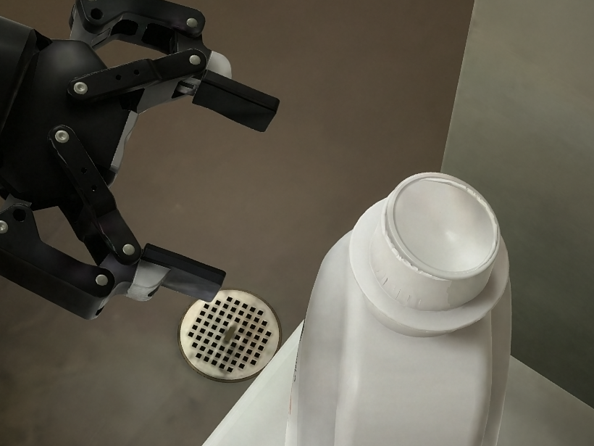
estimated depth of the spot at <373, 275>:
804 millimeters
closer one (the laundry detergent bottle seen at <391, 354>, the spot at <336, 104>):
the laundry detergent bottle seen at <391, 354>
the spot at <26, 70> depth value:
787 millimeters
